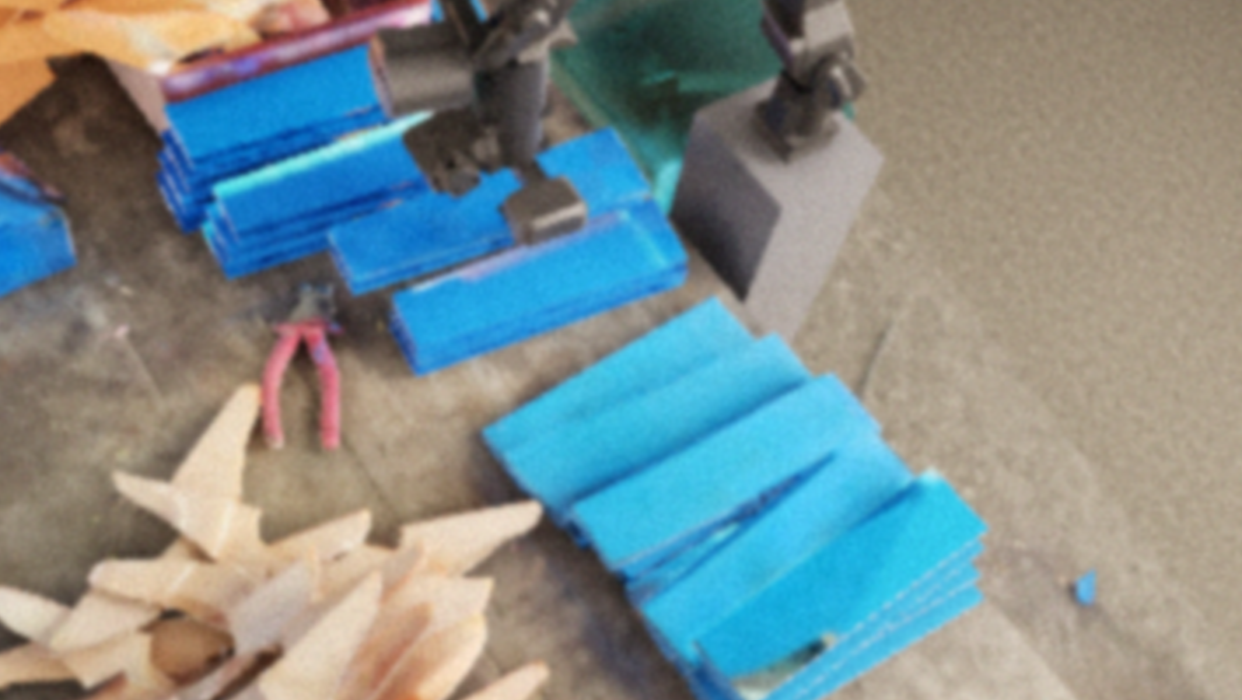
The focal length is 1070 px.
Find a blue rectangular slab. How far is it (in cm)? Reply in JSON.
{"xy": [348, 75], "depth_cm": 102.7}
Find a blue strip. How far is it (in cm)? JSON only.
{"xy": [33, 250], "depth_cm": 95.4}
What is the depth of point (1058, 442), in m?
1.936
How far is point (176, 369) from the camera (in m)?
0.949
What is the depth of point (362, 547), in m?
0.871
